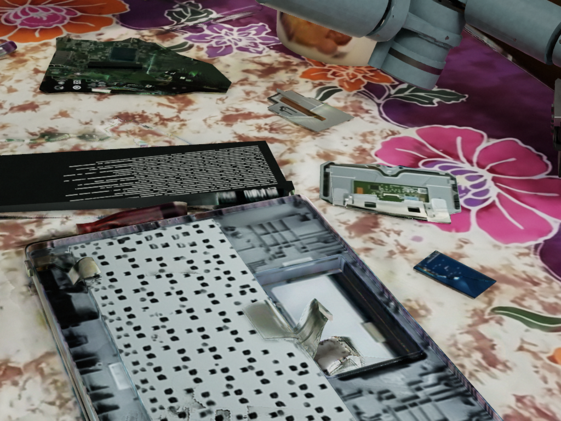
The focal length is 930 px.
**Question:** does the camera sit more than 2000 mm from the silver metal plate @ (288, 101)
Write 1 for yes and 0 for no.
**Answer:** 0

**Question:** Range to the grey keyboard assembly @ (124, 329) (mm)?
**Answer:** 588

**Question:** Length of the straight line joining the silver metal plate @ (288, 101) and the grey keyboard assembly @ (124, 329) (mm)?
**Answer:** 391

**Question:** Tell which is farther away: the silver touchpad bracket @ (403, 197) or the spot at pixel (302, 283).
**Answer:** silver touchpad bracket @ (403, 197)

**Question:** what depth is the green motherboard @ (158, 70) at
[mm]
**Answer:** 955

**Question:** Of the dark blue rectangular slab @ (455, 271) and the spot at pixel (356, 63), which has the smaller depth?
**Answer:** dark blue rectangular slab @ (455, 271)

